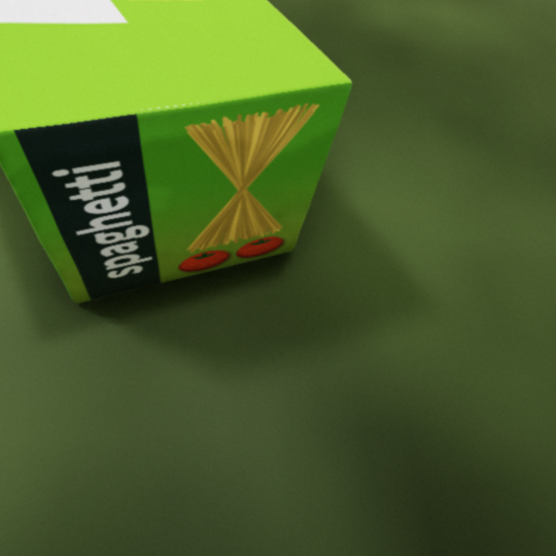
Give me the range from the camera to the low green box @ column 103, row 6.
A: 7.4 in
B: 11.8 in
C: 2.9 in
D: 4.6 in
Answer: C
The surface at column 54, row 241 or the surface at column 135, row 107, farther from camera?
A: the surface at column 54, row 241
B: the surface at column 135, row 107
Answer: A
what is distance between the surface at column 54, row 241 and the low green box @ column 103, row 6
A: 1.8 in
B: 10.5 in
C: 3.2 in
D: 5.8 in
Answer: A
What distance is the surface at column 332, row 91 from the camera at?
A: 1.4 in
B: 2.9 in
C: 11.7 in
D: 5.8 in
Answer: B
